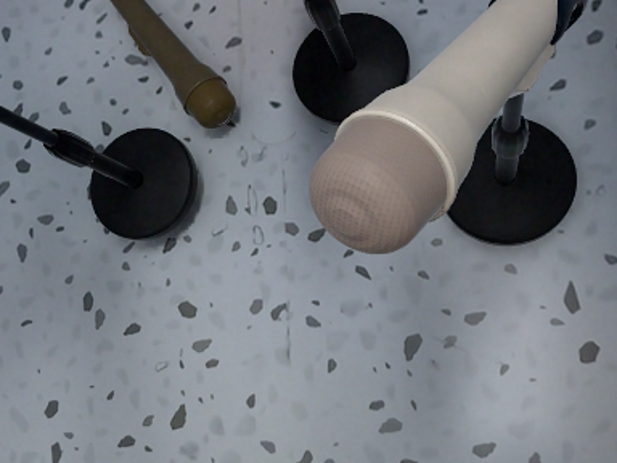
[INFO] d_depth(the brown microphone near 200,90, the cream microphone near 357,193): 40.8 cm
[INFO] d_depth(point 135,98, point 612,327): 15.2 cm
[INFO] d_depth(point 558,381, point 420,180): 32.9 cm
